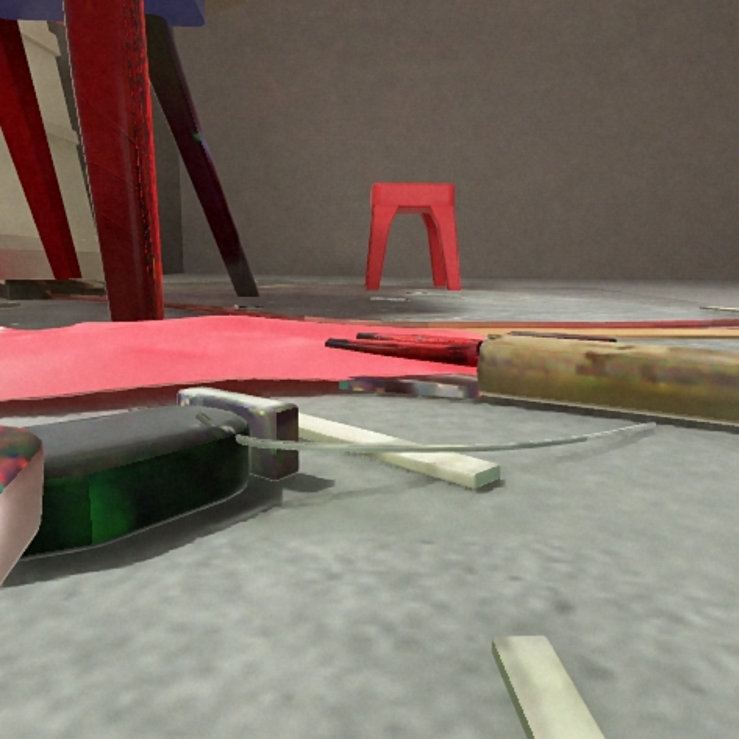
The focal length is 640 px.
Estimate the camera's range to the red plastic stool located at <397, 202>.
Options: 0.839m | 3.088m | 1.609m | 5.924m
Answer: 1.609m
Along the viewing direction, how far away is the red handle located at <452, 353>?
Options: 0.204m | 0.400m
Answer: 0.400m
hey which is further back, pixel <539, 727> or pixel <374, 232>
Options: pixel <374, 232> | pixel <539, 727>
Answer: pixel <374, 232>
